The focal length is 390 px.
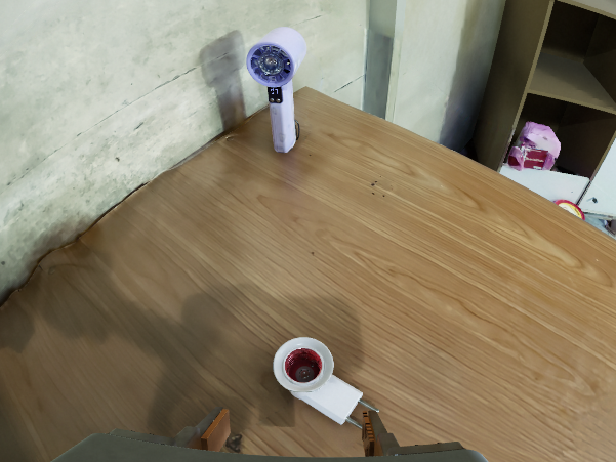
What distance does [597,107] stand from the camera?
97.0 cm

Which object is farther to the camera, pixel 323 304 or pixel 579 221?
pixel 579 221

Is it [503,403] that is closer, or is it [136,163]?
[503,403]

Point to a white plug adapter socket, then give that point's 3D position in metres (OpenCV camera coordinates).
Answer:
[325, 391], at (0.013, 0.127, 0.287)

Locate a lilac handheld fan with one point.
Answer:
(280,50)

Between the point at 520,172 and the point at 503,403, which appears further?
the point at 520,172

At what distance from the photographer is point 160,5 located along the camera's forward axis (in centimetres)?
35.9

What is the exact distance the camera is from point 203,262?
394 millimetres

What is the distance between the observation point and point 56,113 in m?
0.33

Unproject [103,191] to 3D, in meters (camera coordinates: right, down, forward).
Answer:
(-0.251, -0.049, 0.427)

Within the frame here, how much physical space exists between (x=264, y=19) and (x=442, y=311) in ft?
1.44

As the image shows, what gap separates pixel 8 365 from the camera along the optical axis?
31.3 centimetres

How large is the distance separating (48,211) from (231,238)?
220mm

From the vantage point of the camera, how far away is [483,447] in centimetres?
25.8

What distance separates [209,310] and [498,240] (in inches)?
12.44

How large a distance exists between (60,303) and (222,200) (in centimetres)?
22.6

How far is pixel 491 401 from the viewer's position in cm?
28.3

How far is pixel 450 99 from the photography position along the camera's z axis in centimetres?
124.4

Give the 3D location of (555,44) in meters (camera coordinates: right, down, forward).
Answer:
(0.957, -0.742, 1.178)
